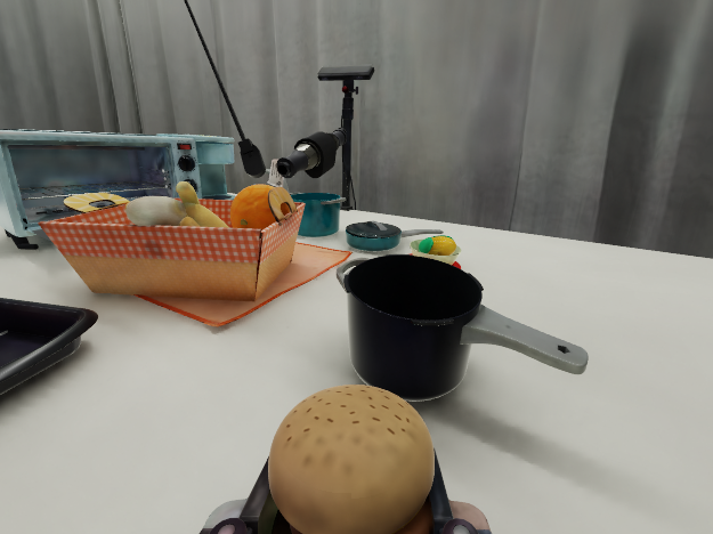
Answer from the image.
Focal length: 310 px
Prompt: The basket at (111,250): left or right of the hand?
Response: left

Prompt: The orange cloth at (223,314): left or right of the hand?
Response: left

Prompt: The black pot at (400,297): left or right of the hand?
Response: right

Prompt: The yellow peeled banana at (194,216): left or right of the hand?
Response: left

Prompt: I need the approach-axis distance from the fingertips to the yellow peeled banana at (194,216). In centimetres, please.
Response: 24.2 cm

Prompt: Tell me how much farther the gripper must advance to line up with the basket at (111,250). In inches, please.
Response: 8.8 in

